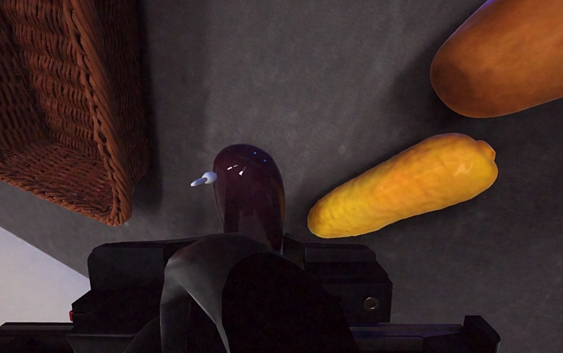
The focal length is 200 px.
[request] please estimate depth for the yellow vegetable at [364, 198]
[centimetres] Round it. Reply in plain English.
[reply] The camera is separated from the yellow vegetable at [364, 198] by 14 centimetres.
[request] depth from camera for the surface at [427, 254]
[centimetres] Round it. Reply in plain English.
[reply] The depth of the surface at [427, 254] is 19 centimetres.
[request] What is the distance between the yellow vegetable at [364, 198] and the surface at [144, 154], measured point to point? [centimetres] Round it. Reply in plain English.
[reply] The estimated distance from the surface at [144, 154] to the yellow vegetable at [364, 198] is 23 centimetres.
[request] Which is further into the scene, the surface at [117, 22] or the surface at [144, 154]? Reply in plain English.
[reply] Ranking the surface at [117, 22] and the surface at [144, 154] by depth, the farther comes out as the surface at [144, 154].
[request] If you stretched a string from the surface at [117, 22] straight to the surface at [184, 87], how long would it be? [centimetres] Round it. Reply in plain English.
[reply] As the crow flies, the surface at [117, 22] to the surface at [184, 87] is 6 centimetres.
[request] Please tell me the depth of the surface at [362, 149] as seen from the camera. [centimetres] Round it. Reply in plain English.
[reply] The distance between the lens and the surface at [362, 149] is 16 centimetres.
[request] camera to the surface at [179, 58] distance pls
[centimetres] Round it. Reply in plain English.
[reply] Seen from the camera, the surface at [179, 58] lies at a depth of 17 centimetres.
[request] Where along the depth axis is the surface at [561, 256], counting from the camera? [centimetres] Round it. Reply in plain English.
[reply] The range from the camera to the surface at [561, 256] is 16 centimetres.
